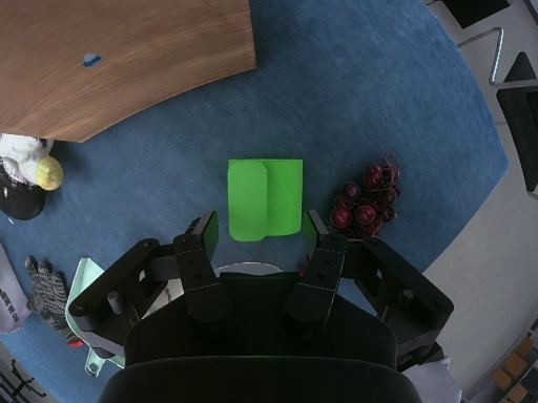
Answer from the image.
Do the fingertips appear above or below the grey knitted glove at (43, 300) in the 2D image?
above
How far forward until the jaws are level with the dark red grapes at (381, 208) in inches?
roughly 2.0 inches
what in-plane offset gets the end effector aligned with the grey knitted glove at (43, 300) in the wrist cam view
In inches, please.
left by 13.4 inches; down by 5.9 inches
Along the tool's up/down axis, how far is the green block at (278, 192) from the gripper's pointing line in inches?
up by 0.5 inches
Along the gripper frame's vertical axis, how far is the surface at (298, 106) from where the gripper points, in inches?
up by 3.2 inches
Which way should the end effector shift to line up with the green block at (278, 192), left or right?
right
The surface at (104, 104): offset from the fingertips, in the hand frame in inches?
left by 5.2 inches; up by 3.6 inches; forward by 1.5 inches
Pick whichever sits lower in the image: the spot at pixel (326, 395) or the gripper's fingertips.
the spot at pixel (326, 395)
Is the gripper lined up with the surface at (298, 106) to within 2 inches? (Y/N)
N
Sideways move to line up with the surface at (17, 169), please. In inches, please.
left by 10.4 inches
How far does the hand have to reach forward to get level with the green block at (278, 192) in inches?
roughly 1.4 inches
